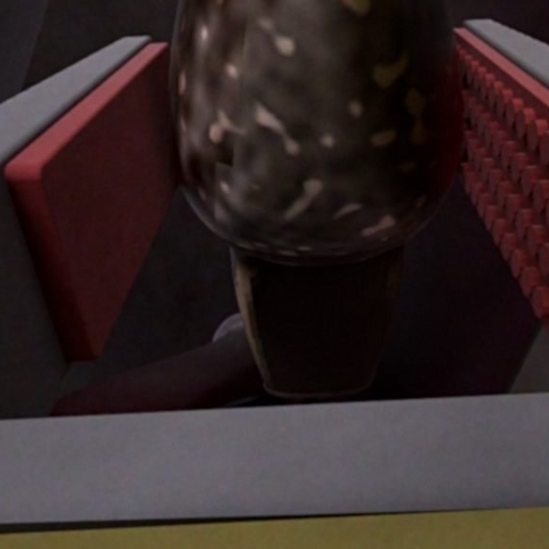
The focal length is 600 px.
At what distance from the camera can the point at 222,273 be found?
14.67 inches

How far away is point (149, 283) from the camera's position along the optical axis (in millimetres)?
368

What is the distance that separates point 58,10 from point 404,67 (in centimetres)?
30.3

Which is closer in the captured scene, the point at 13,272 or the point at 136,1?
the point at 13,272

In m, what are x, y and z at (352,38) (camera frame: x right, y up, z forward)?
(0.009, 0.026, 0.065)

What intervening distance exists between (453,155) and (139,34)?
284mm

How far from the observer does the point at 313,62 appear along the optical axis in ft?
0.215

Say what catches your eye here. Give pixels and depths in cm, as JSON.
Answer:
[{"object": "glitter shoe", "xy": [267, 95], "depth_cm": 6.9}]

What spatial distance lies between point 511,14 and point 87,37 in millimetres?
228

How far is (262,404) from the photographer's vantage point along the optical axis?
20.7cm

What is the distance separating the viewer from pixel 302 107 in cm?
6.8

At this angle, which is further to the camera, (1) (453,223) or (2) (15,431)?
(1) (453,223)

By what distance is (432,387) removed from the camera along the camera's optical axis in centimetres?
16.2

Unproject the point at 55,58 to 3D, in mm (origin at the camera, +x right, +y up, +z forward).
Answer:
(-115, 115, 325)

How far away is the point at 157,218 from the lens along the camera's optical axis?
8.8cm

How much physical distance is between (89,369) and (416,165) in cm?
33.8

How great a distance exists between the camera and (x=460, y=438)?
22 millimetres

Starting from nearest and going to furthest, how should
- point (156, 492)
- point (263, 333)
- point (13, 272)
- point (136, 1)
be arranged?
point (156, 492) → point (13, 272) → point (263, 333) → point (136, 1)
